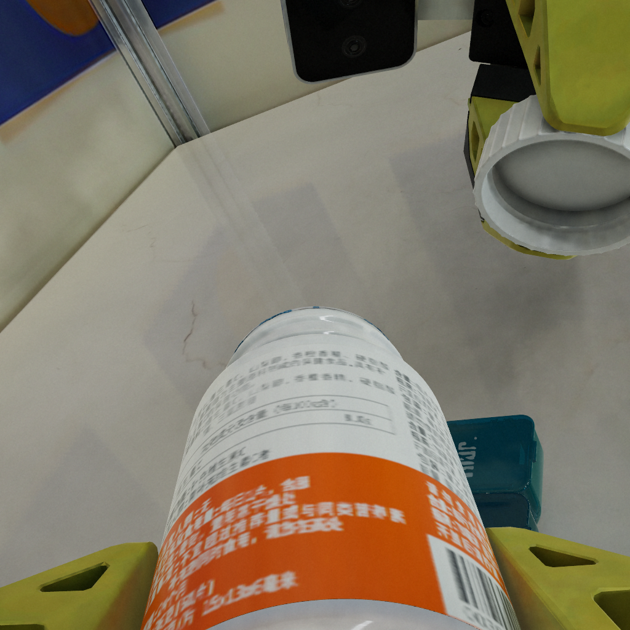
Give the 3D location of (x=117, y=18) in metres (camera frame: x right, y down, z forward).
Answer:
(-0.235, -0.352, 0.786)

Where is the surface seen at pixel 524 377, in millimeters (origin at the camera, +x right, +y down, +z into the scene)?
(79, 23, 249)

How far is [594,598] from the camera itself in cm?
6.8

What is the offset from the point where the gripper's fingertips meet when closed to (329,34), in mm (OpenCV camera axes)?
(3, -124, 117)

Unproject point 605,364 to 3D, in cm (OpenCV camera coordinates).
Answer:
(10.4, 1.8, 23.7)

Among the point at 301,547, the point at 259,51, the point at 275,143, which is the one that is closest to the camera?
the point at 301,547

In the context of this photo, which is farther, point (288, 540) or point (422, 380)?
point (422, 380)

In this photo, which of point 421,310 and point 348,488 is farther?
point 421,310

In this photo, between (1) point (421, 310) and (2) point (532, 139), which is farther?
(1) point (421, 310)

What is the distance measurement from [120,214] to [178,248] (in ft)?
0.632

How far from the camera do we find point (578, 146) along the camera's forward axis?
0.515ft

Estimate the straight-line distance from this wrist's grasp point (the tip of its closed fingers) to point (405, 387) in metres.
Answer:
0.026

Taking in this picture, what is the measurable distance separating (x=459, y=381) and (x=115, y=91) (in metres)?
0.664

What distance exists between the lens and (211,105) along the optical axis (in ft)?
2.817

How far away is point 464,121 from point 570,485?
341mm

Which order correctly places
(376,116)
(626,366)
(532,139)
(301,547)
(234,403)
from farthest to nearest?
(376,116) → (626,366) → (532,139) → (234,403) → (301,547)

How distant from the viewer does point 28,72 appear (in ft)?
2.185

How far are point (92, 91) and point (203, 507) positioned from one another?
763 mm

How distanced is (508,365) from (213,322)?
0.196 m

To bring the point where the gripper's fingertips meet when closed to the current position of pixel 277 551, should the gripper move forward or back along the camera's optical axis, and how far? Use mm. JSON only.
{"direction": "back", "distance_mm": 32}

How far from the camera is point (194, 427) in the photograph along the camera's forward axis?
10.0cm

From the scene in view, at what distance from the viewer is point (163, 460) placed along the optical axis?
0.306 metres

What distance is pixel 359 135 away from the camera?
1.835 feet

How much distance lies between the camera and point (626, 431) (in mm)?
210

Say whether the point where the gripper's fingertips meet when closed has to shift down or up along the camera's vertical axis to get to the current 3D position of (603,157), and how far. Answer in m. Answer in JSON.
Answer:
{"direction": "up", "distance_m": 0.071}

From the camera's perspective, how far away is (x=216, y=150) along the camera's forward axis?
731mm

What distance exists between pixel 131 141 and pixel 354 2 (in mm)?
641
